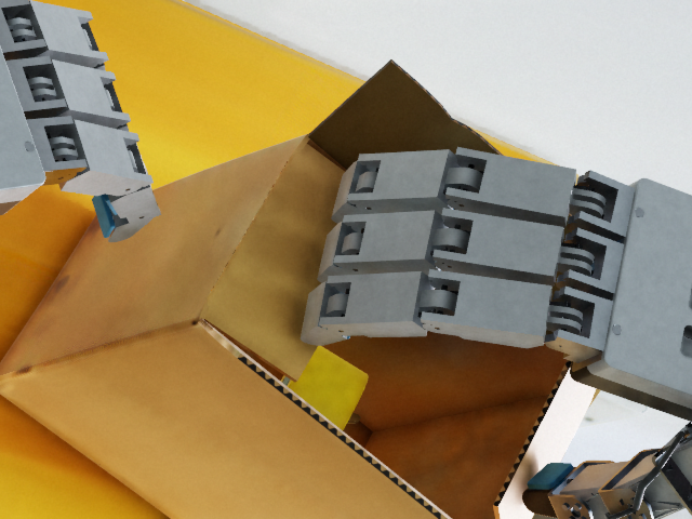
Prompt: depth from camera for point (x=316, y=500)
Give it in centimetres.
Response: 174 centimetres.

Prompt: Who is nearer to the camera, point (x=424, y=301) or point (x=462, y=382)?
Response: Point (x=424, y=301).

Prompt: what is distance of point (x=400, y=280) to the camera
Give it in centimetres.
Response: 159 centimetres.

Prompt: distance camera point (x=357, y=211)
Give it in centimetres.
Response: 165 centimetres.

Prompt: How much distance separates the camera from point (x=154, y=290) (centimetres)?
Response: 169 centimetres.

